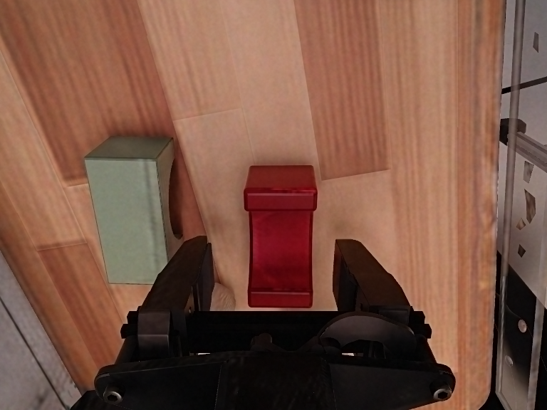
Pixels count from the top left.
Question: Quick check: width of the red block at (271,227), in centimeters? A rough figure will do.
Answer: approx. 3 cm

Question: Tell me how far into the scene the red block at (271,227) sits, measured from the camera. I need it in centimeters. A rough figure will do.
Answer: approx. 19 cm

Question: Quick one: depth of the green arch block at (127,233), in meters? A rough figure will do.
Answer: approx. 0.18 m

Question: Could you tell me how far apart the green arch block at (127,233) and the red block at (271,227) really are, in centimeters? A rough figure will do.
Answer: approx. 6 cm

